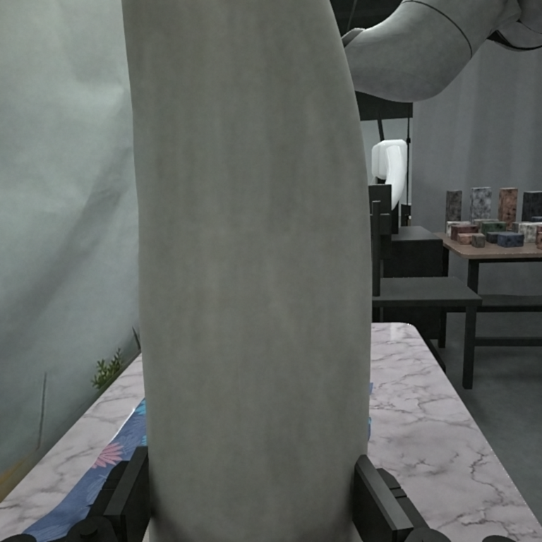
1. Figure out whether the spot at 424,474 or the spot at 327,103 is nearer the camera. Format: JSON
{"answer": "spot at 327,103"}
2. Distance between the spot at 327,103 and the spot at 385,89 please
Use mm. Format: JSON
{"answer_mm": 468}
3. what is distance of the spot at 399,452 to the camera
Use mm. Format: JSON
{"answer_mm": 662}
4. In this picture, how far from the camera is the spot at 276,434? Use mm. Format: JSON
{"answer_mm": 120}
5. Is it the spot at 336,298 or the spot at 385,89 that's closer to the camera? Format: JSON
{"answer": "spot at 336,298"}
